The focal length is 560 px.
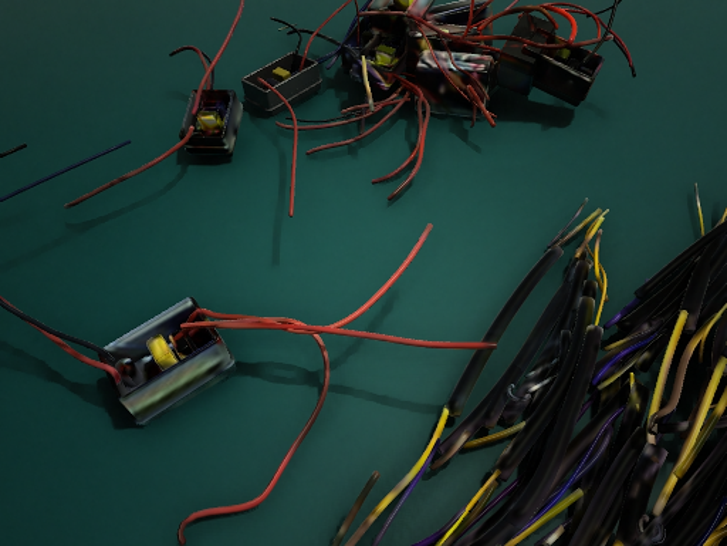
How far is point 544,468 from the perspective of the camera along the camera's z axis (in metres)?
0.16

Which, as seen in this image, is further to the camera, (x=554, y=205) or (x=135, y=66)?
(x=135, y=66)

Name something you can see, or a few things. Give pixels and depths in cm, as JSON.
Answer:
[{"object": "open module", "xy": [175, 371], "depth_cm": 19.5}]

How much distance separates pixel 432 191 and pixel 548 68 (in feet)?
0.32

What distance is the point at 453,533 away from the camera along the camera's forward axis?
0.16 metres

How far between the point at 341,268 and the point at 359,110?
13.9cm

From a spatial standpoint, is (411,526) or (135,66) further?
(135,66)

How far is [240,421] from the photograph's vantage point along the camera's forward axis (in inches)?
7.89

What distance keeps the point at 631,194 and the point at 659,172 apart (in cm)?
2.6

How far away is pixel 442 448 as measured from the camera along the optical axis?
0.588ft

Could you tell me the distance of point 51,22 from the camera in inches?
19.08

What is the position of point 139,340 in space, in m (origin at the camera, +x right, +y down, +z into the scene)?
(-0.084, 0.025, 0.210)

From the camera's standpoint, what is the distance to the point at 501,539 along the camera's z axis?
0.15m

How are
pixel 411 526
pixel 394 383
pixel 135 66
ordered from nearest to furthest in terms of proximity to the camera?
pixel 411 526, pixel 394 383, pixel 135 66

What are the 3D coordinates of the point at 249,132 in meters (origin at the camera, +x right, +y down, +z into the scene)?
(-0.069, -0.085, 0.338)

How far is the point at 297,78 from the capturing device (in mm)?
347

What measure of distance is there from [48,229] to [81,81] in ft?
0.55

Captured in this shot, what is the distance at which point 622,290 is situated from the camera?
23.3cm
